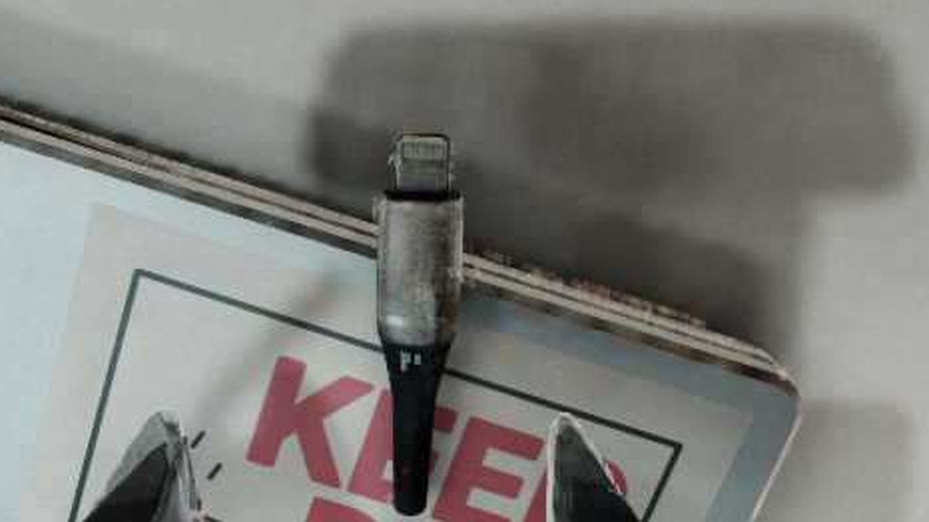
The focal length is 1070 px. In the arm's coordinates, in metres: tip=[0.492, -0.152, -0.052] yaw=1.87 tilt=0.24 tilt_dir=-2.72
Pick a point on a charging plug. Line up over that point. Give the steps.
Charging plug: at (421, 166)
Where the gripper would land: (391, 357)
Gap right in the image ≈ 0.005 m
Gap up in the image ≈ 0.025 m
Image right, in the arm's axes = (cos(yaw), sin(yaw)) = (cos(1.87), sin(1.87)) = (-0.295, 0.956)
Image up, in the arm's axes = (-sin(yaw), cos(yaw)) = (-0.956, -0.295)
Move = gap right × image right + gap up × image up = 0.005 × (-0.295, 0.956) + 0.025 × (-0.956, -0.295) = (-0.025, -0.003) m
Target = tip + move = (0.492, -0.152) + (-0.025, -0.003) = (0.467, -0.155) m
Distance to move = √((-0.025)² + (-0.003)²) = 0.025 m
Already lined up (within 0.02 m)? 0.025 ≥ 0.02, so no
